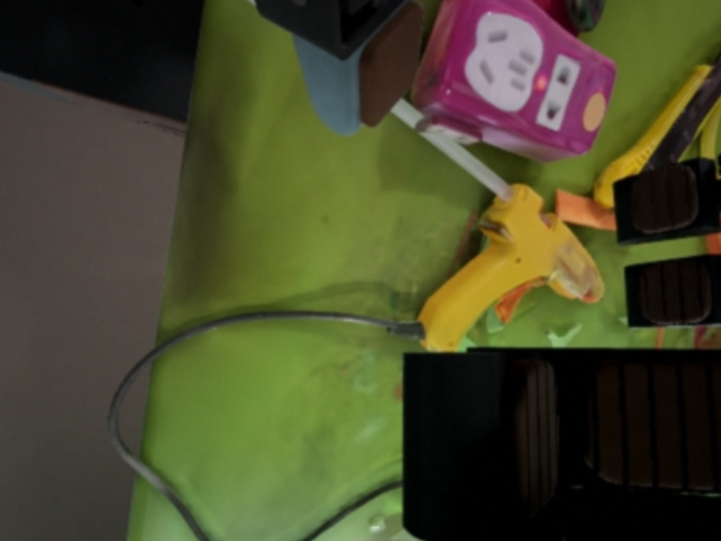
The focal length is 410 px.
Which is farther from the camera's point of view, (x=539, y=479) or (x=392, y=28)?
(x=392, y=28)

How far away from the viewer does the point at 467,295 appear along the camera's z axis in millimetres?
232

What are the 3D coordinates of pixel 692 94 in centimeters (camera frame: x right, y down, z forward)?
(21.8, -11.3, 26.3)

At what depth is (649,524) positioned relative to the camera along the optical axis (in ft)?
0.169

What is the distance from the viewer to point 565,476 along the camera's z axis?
0.186 feet

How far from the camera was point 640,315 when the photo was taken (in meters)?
0.115

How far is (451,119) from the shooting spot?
0.216 metres

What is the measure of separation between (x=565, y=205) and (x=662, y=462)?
240 mm

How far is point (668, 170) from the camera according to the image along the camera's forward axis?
0.111 meters

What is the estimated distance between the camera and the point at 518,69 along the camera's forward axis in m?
0.201

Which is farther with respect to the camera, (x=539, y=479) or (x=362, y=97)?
(x=362, y=97)

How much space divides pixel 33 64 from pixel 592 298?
2.416 feet

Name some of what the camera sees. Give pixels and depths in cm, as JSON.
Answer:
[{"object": "yellow utility knife", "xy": [712, 84], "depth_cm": 26.4}, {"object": "magenta power strip", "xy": [529, 61], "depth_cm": 20.2}, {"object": "yellow glue gun", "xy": [557, 256], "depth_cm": 24.4}, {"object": "glue gun cable", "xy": [178, 337], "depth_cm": 21.0}]

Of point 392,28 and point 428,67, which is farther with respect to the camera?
point 428,67

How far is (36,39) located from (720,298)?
0.779m

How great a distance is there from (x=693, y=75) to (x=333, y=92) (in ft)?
0.995

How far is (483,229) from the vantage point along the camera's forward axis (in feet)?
0.801

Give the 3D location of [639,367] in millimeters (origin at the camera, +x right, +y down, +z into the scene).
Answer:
(40, 14, 54)
